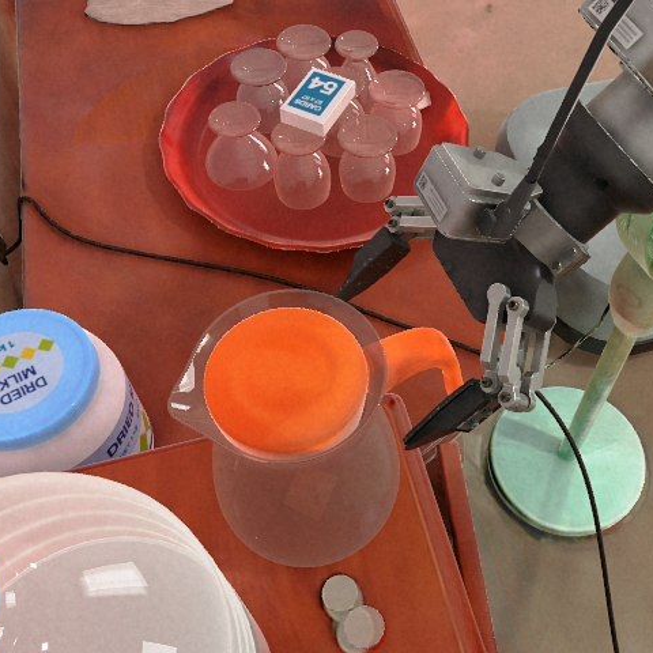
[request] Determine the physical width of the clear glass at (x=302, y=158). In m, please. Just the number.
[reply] 0.061
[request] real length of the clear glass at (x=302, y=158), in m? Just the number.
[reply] 0.092
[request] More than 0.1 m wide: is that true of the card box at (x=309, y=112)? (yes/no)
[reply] no
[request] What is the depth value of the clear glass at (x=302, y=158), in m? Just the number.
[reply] 0.852
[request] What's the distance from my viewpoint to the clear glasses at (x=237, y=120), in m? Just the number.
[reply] 0.874
